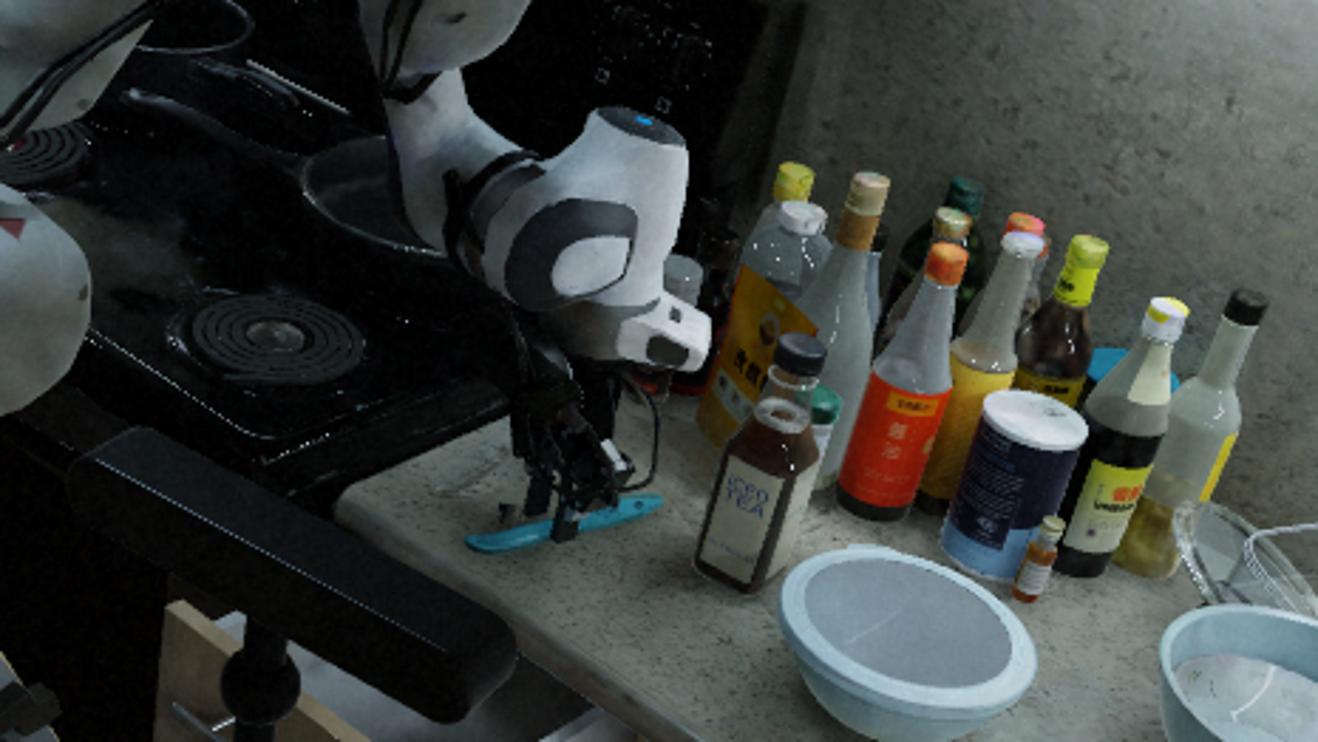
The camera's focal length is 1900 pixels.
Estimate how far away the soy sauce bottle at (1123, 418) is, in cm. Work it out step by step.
Physical size ≈ 25.5 cm
Edges: (1071, 577), (1164, 297)
Apparent size = √((1164 − 1071)² + (577 − 297)²) = 295 px
Distance = focal length × physical size / apparent size = 1900 × 25.5 / 295 = 164.2 cm
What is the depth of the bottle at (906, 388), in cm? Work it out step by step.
Physical size ≈ 21.7 cm
Edges: (864, 517), (941, 286)
Apparent size = √((941 − 864)² + (517 − 286)²) = 243 px
Distance = focal length × physical size / apparent size = 1900 × 21.7 / 243 = 169.7 cm
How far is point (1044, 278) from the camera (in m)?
1.729
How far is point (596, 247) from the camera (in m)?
1.324
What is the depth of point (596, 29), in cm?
184.3
